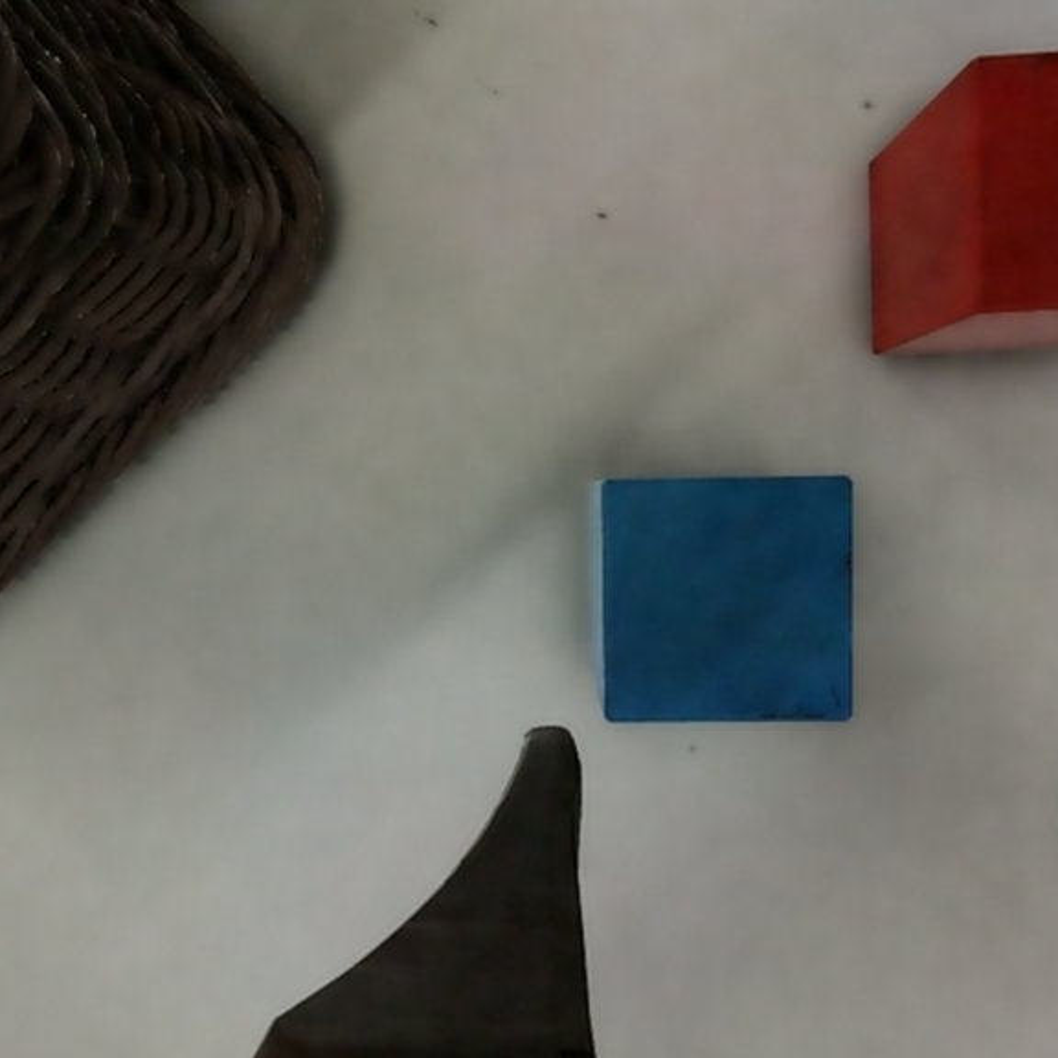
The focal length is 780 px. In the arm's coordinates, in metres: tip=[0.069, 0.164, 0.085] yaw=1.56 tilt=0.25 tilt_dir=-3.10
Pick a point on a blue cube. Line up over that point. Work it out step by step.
Blue cube: at (711, 612)
Going straight down, the gripper lands at: (751, 704)
Error right in the picture: about -0.007 m
Error up in the picture: about 0.018 m
Picture right, in the arm's axes = (cos(yaw), sin(yaw)) = (cos(1.56), sin(1.56)) = (0.011, 1.000)
Picture up, in the arm's axes = (-sin(yaw), cos(yaw)) = (-1.000, 0.011)
Move = error right * picture right + error up * picture up = -0.007 * (0.011, 1.000) + 0.018 * (-1.000, 0.011) = (-0.018, -0.007) m
New position = tip + move = (0.069, 0.164) + (-0.018, -0.007) = (0.051, 0.157) m
Length of the move = sqrt((-0.018)^2 + (-0.007)^2) = 0.019 m
Lined up before moving (within 0.02 m)? 0.019 < 0.02, so yes
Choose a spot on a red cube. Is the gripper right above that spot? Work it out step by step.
Red cube: at (985, 248)
Going straight down, the gripper lands at: (751, 704)
Error right in the picture: about 0.045 m
Error up in the picture: about 0.088 m
Picture right, in the arm's axes = (cos(yaw), sin(yaw)) = (cos(1.56), sin(1.56)) = (0.011, 1.000)
Picture up, in the arm's axes = (-sin(yaw), cos(yaw)) = (-1.000, 0.011)
Move = error right * picture right + error up * picture up = 0.045 * (0.011, 1.000) + 0.088 * (-1.000, 0.011) = (-0.088, 0.046) m
New position = tip + move = (0.069, 0.164) + (-0.088, 0.046) = (-0.019, 0.210) m
Length of the move = sqrt((-0.088)^2 + 0.046^2) = 0.099 m
Lined up (within 0.02 m)? 0.099 >= 0.02, so no
